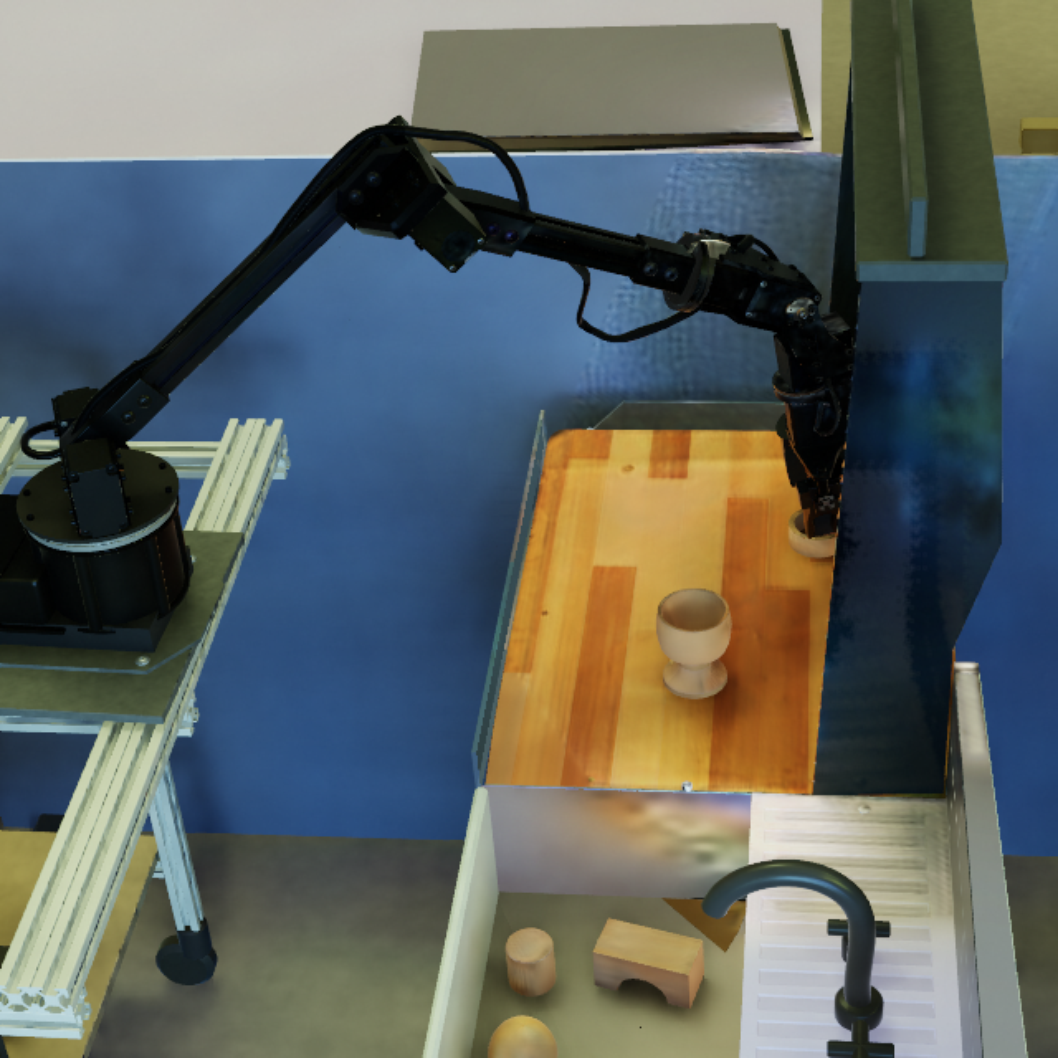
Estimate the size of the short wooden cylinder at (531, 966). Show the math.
Actual size ≈ 4.1 cm
Edge pixels: (527, 927), (534, 996)
Size in pixels = √((534 − 527)² + (996 − 927)²) = 69 px
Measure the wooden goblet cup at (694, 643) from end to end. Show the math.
Actual size ≈ 7.1 cm
Edge pixels: (694, 588), (694, 699)
Size in pixels = 699 − 588 = 111 px
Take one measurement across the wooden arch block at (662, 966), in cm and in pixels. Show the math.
Actual size ≈ 6.8 cm
Edge pixels: (593, 949), (702, 976)
Size in pixels = √((702 − 593)² + (976 − 949)²) = 112 px
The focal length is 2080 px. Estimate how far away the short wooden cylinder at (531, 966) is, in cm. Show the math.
Depth = focal length × actual size ÷ size in pixels = 2080 × 4.1 ÷ 69 = 123.6 cm
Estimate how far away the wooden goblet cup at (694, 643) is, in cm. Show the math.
Depth = focal length × actual size ÷ size in pixels = 2080 × 7.1 ÷ 111 = 133.0 cm
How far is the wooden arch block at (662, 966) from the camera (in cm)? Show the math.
Depth = focal length × actual size ÷ size in pixels = 2080 × 6.8 ÷ 112 = 126.3 cm
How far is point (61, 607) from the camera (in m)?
1.29
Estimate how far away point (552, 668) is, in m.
1.36
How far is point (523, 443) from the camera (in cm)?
168.3
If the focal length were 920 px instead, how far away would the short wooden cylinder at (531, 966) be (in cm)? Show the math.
Depth = focal length × actual size ÷ size in pixels = 920 × 4.1 ÷ 69 = 54.7 cm
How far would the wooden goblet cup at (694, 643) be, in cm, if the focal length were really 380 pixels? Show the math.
Depth = focal length × actual size ÷ size in pixels = 380 × 7.1 ÷ 111 = 24.3 cm
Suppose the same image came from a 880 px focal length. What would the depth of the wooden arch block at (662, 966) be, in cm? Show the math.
Depth = focal length × actual size ÷ size in pixels = 880 × 6.8 ÷ 112 = 53.4 cm
